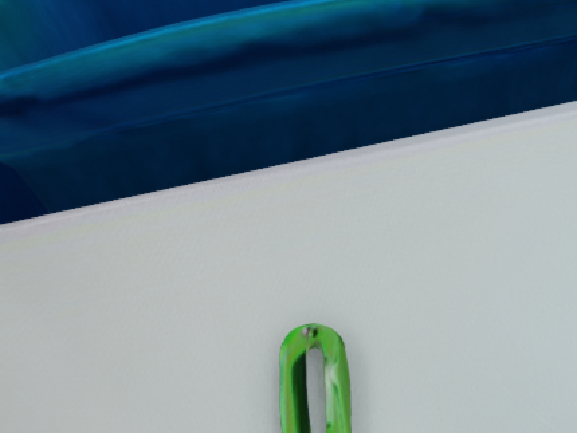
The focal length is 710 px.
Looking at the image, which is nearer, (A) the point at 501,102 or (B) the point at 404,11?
(B) the point at 404,11

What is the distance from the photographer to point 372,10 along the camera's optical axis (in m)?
0.305

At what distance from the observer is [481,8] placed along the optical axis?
31.2 cm

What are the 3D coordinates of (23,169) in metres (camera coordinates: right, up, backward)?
(-0.155, 0.024, -0.394)

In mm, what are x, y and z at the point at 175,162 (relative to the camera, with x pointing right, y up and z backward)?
(-66, 31, -410)

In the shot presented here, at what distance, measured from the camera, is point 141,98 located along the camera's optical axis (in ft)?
1.100

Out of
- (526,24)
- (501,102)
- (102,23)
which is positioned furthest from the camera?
(102,23)

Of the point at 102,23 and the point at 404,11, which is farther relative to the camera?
the point at 102,23

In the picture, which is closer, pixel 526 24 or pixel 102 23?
pixel 526 24

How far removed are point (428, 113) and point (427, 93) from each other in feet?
0.065

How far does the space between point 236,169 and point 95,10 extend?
34.3 cm

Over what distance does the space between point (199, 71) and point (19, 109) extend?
0.285ft

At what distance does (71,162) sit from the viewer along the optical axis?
15.32 inches

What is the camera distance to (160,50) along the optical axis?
0.303 m

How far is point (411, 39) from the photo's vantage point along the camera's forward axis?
1.092 feet

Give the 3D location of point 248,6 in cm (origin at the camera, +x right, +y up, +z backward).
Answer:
(-4.4, 21.7, -71.1)

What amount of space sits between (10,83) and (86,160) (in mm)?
93

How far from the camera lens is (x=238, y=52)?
31.2cm

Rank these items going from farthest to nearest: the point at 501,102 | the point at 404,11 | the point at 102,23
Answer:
the point at 102,23, the point at 501,102, the point at 404,11

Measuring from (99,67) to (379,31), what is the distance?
0.423ft

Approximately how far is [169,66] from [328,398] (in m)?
0.166

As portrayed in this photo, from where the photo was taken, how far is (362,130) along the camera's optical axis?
419mm

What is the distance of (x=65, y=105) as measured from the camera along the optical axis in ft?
1.051
